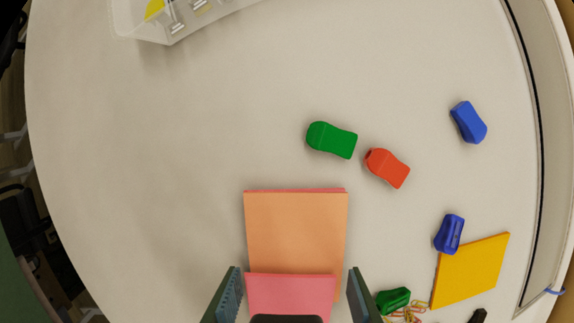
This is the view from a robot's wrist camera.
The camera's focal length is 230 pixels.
[request] Does the green pencil sharpener seen at <315, 134> appear on the left or right relative to the tool tip?
A) left
B) right
[reply] B
[request] how far till the fingertips are even with the green pencil sharpener seen at <315, 134>
[reply] 2.0 centimetres
[request] Which way should the end effector shift to line up with the blue pencil sharpener seen at <450, 239>, left or right?
A) left
B) right
[reply] B
[request] Estimate depth: the blue pencil sharpener seen at <450, 239>.
A) 8.2 centimetres
B) 1.9 centimetres
C) 4.0 centimetres
D) 16.9 centimetres
[reply] D
[request] I'm trying to aim at point <114, 99> — tell me the sideways and up/down shift.
A) left 16.5 centimetres / down 14.4 centimetres
B) right 16.5 centimetres / down 14.4 centimetres
C) right 16.5 centimetres / up 14.4 centimetres
D) left 16.5 centimetres / up 14.4 centimetres
[reply] D
[request] With 9 centimetres more along my pointing direction, would I still be short of point <224, 200>?
A) No
B) Yes
[reply] A
[request] How far does point <224, 200> sit to either side of the jaws?
A) left 5.5 centimetres
B) right 5.5 centimetres
[reply] A
